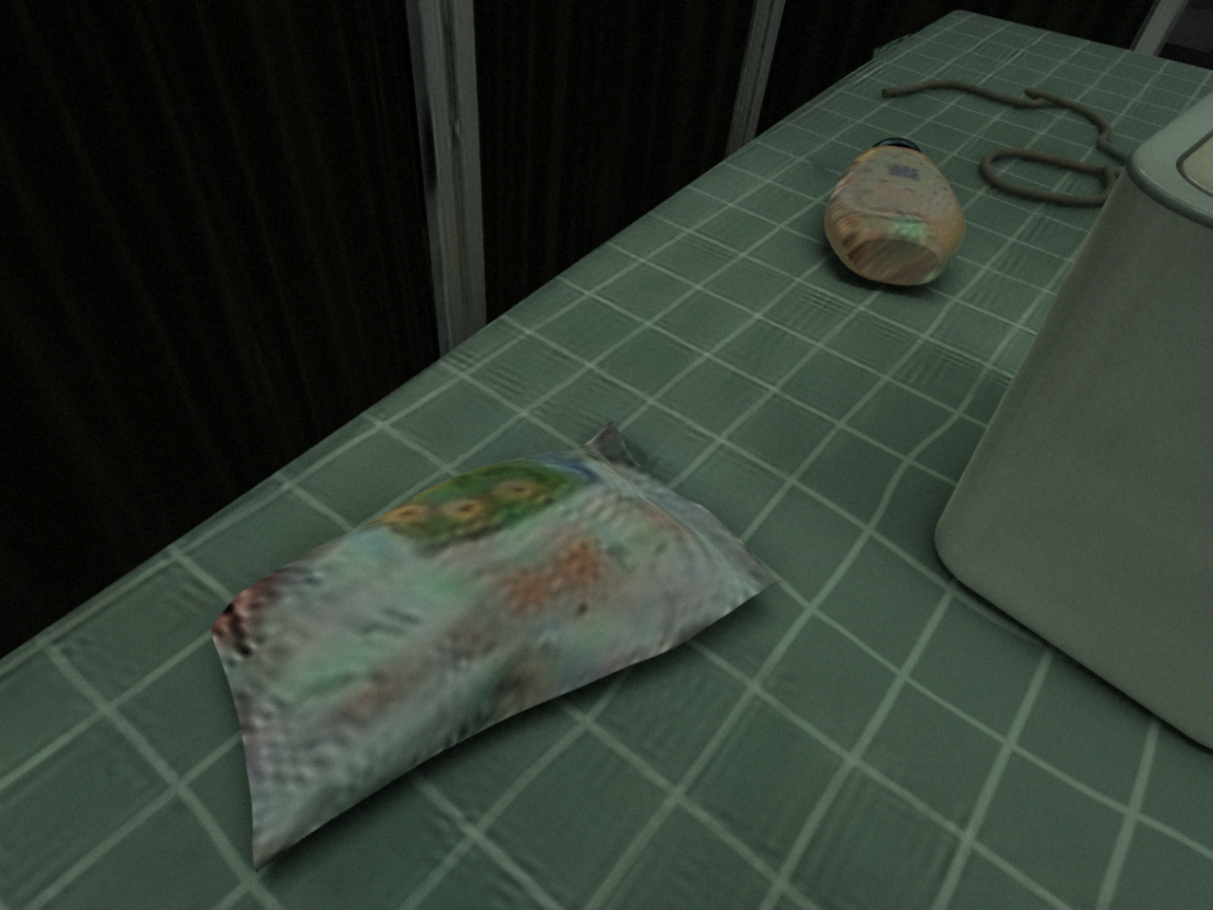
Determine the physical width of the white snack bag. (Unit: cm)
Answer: approx. 8.3 centimetres
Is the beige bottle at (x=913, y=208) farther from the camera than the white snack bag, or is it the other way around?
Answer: the beige bottle
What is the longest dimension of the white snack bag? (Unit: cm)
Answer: approx. 17.1 centimetres
